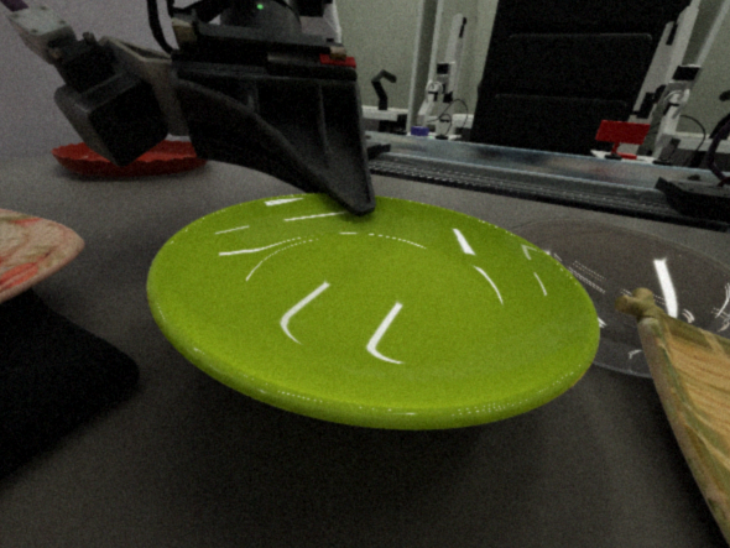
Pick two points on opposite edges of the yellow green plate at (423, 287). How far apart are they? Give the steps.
Physical size ≈ 12.8 cm
Opposite edges: (147, 279), (598, 343)
Size in the image = sqrt((598 - 147)^2 + (343 - 279)^2) = 456 px
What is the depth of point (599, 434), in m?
0.116
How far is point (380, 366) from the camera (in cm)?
9.2
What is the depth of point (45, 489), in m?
0.090
